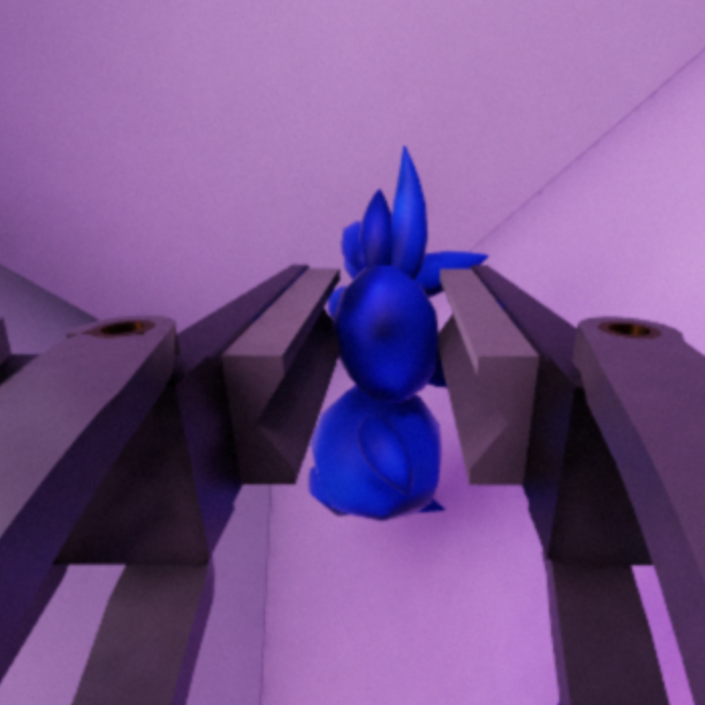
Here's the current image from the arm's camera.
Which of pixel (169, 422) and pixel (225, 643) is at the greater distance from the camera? pixel (225, 643)
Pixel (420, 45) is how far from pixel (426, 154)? 4.5 cm
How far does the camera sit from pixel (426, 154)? 23.7 cm
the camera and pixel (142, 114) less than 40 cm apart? yes
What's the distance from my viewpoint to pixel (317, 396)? 8.6 cm
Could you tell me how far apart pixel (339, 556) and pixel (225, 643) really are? 6.1 cm
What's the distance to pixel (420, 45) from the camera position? 21.0 cm
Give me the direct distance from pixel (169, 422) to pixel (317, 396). 3.9 cm
